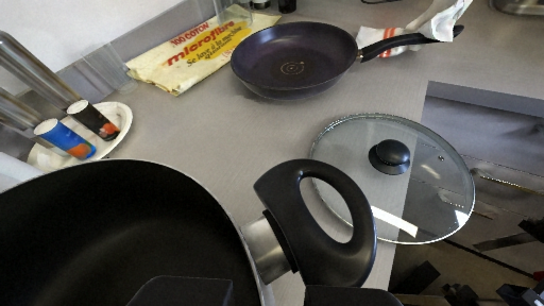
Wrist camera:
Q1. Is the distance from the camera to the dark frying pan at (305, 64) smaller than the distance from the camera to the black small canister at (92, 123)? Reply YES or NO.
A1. NO

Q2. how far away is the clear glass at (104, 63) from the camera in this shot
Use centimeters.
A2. ~48.8 cm

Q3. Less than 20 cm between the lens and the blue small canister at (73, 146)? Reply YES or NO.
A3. NO

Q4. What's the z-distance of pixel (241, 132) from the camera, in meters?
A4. ~0.424 m

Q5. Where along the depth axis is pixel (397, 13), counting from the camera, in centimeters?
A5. ~64.8 cm

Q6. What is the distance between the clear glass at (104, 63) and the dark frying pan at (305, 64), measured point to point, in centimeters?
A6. ~51.5 cm

